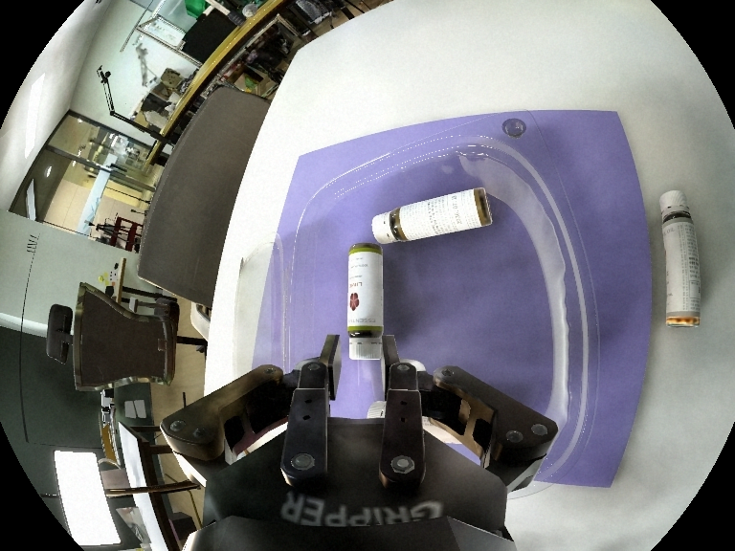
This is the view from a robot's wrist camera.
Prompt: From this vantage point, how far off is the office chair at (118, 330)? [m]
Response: 0.919

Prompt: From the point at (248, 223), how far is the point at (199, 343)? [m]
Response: 1.571

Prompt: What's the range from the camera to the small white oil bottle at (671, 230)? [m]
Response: 0.082

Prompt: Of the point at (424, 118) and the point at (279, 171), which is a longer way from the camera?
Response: point at (279, 171)

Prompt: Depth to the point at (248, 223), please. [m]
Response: 0.331

